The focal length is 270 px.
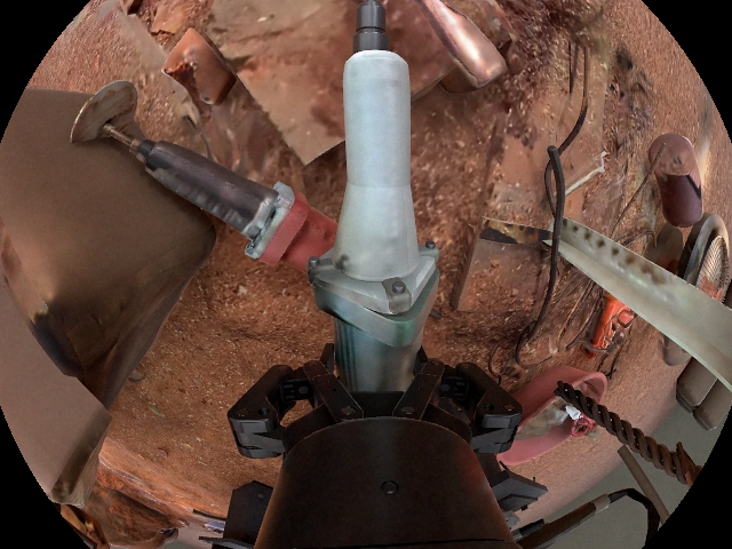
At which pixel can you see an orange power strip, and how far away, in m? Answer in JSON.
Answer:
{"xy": [601, 333], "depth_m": 0.384}

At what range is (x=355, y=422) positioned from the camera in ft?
0.24

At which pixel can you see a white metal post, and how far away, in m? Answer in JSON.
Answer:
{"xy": [602, 255], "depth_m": 0.205}

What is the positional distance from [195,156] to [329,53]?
12.7cm

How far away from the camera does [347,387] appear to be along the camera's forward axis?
7.63 inches

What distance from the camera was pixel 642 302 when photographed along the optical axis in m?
0.14

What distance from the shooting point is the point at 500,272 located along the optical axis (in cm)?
31.6

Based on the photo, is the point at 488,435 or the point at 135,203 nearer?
the point at 488,435

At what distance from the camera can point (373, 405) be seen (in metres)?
0.12

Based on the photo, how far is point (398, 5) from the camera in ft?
0.43

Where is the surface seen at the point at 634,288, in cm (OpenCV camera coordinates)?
(25.1, 1.3, 16.0)

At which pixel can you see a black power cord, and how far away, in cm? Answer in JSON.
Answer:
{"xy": [528, 333], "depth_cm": 35.5}

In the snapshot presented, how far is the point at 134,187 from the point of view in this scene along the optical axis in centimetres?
14.5

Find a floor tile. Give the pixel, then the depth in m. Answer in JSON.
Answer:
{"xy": [500, 279], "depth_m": 0.320}

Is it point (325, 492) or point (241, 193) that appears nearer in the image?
point (325, 492)

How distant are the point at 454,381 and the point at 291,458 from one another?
11.0 centimetres

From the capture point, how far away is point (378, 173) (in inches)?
4.43

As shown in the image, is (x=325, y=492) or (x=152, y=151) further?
(x=152, y=151)

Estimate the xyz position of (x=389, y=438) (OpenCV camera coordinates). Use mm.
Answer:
(6, 45, 63)

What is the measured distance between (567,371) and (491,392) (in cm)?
47.6

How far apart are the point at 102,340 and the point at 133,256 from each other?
0.06 meters
